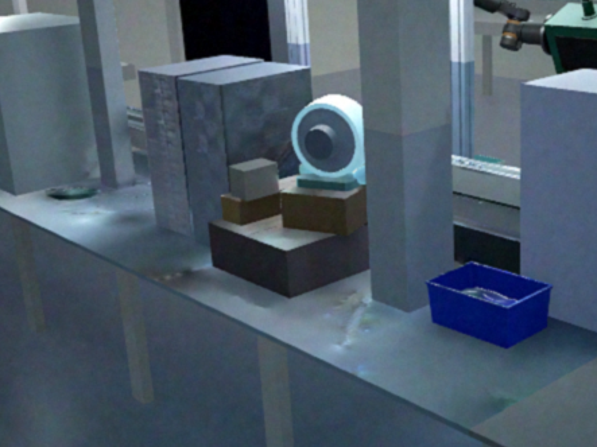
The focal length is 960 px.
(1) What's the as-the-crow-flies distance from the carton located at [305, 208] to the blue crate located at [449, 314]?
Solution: Approximately 1.9 feet
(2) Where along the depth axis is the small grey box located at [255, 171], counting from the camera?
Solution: Approximately 9.1 feet
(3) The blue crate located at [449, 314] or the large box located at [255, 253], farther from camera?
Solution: The large box
